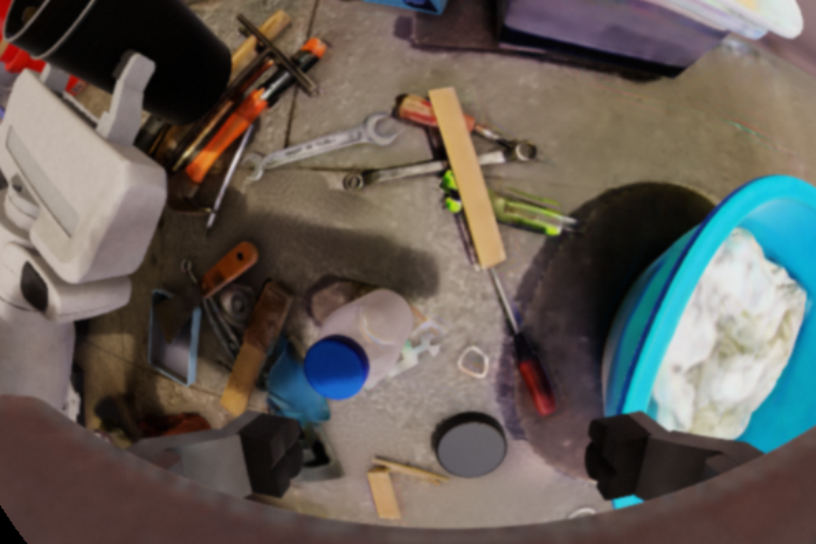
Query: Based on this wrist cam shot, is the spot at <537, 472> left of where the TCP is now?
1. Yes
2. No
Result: 2
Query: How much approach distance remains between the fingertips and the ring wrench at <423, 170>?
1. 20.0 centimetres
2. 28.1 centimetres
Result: 2
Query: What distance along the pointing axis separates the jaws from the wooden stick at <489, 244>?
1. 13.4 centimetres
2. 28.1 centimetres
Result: 2
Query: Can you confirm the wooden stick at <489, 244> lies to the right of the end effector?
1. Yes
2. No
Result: 1
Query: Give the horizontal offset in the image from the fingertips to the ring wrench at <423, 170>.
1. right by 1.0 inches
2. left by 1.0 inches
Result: 2
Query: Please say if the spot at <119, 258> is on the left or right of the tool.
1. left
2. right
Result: 1
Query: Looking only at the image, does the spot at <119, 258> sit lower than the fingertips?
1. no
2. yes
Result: 1
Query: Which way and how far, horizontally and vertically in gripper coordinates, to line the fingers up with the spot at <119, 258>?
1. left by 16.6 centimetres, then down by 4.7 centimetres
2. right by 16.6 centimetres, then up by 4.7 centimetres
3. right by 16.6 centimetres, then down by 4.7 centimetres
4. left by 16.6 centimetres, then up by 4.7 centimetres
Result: 4
